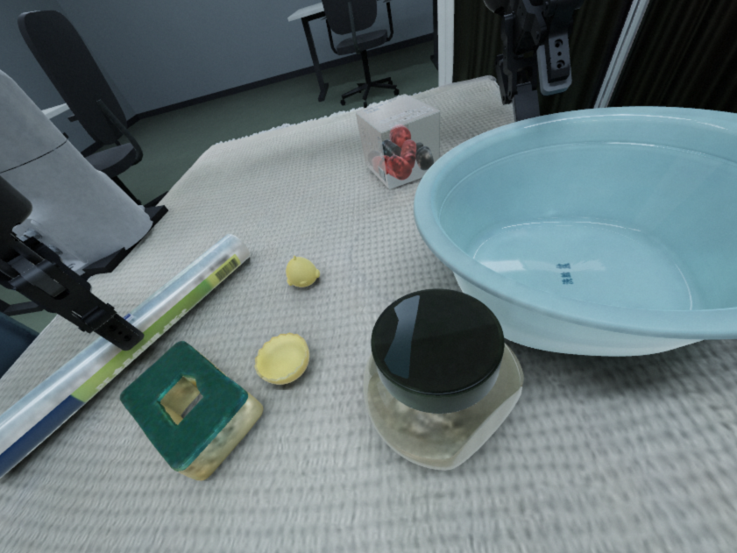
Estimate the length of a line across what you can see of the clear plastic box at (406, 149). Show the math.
Real span ≈ 12.8 cm
Edge pixels: (389, 100), (417, 179)
Apparent span = √((417 - 389)² + (179 - 100)²) = 84 px
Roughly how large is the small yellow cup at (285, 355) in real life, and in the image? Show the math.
Real span ≈ 4.7 cm
Edge pixels: (262, 378), (303, 338)
Apparent span = √((303 - 262)² + (378 - 338)²) = 57 px
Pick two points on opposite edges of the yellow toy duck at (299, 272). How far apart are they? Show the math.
Real span ≈ 3.7 cm
Edge pixels: (285, 269), (319, 276)
Apparent span = √((319 - 285)² + (276 - 269)²) = 35 px
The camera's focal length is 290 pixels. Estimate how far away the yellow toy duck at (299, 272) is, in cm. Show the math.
Depth = focal length · real span / apparent span = 290 · 3.7 / 35 = 30.7 cm
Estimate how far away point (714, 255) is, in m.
0.23
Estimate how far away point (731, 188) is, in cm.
21.9
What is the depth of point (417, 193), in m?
0.24
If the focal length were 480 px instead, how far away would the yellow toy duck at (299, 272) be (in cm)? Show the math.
Depth = focal length · real span / apparent span = 480 · 3.7 / 35 = 50.7 cm
